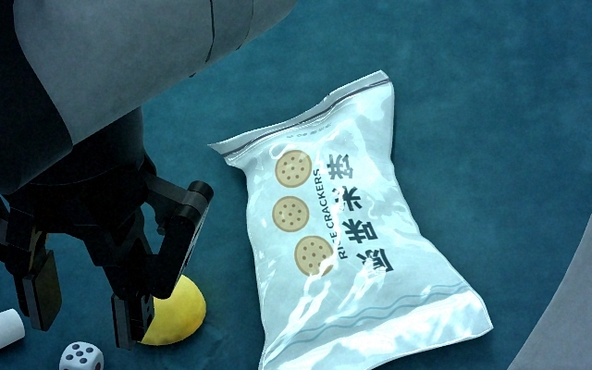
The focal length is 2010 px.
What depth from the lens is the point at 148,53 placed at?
0.703m

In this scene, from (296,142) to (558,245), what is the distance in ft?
0.500

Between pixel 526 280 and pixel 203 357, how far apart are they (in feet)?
0.576

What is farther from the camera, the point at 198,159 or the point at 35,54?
the point at 198,159

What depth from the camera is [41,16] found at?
66.1 centimetres

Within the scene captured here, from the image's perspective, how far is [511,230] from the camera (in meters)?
1.086

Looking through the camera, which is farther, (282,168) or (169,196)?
(282,168)

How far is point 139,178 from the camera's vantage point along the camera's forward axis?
0.893 m

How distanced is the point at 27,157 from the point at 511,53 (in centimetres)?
56.5

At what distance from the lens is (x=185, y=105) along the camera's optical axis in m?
1.177

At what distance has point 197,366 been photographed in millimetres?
1020

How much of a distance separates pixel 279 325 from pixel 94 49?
0.360 metres

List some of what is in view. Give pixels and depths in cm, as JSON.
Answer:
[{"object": "snack bag", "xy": [369, 263], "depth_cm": 103.2}]

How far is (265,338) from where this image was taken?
1.033 m

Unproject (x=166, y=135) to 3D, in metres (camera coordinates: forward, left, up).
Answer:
(1.157, 0.074, 0.028)

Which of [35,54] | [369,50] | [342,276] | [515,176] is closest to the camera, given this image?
[35,54]

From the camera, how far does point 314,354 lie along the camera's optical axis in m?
1.015

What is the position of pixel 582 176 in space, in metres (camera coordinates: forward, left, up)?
(1.116, -0.159, 0.005)
